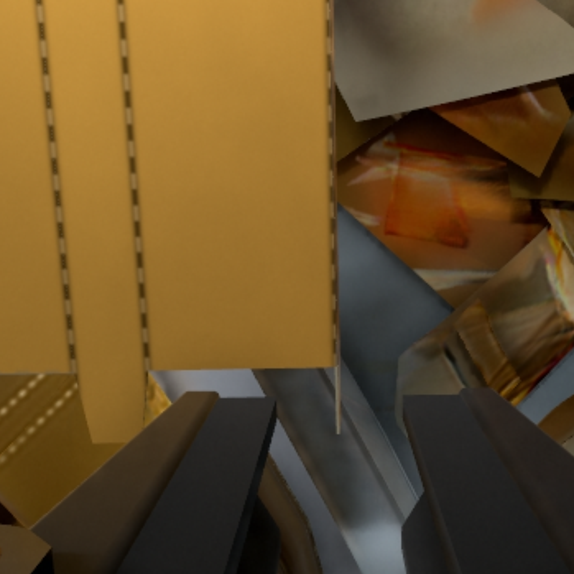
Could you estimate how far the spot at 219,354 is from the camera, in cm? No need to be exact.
It's 12 centimeters away.

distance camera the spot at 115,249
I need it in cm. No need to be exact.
That's 12 centimeters.

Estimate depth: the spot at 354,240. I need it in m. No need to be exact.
Somewhere near 0.30 meters.

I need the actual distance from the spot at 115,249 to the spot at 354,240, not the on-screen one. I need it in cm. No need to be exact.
~19 centimeters

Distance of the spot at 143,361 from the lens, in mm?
About 117 millimeters from the camera.

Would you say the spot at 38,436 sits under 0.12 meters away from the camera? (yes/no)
No

